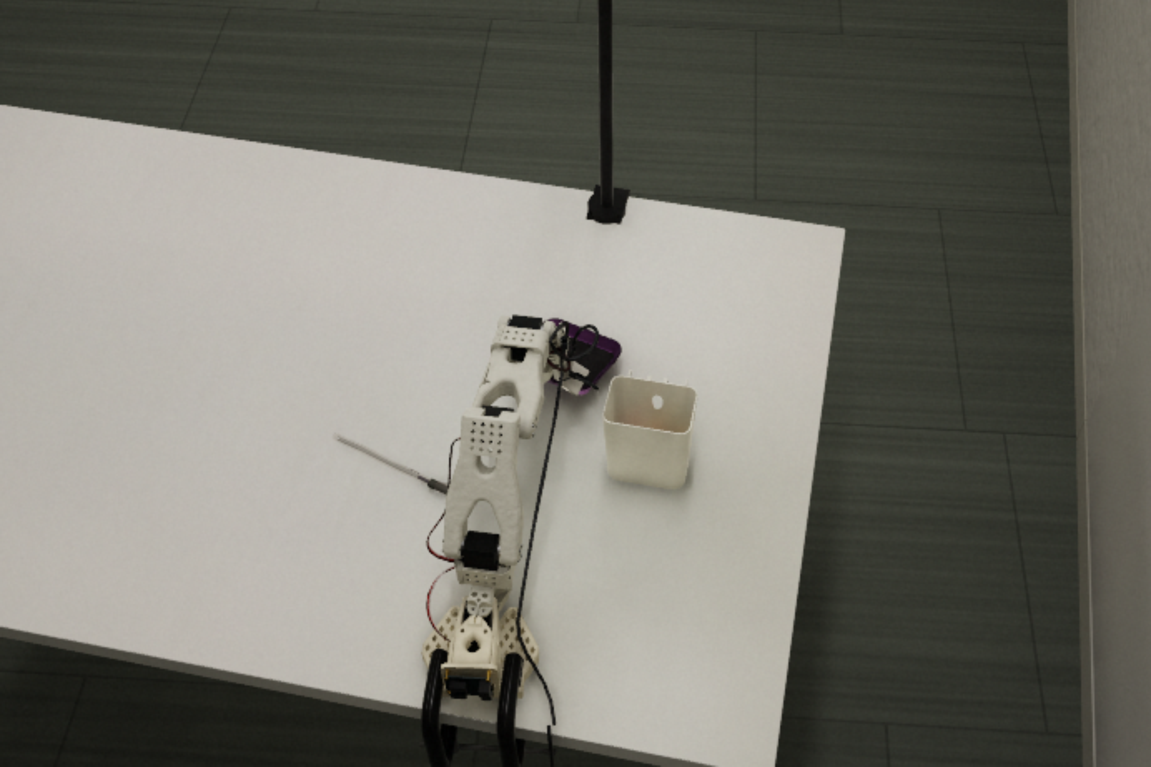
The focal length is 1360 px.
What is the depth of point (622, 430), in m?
1.361
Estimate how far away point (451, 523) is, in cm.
122.9
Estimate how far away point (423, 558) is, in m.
1.377
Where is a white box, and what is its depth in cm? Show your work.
Pixel: (649, 431)
Edge pixels: (604, 421), (691, 436)
Apparent size = √((691 - 604)² + (436 - 421)²) = 88 px
True size ≈ 8.9 cm
Distance from the camera = focal length · true size / apparent size = 1360 · 8.9 / 88 = 137.5 cm
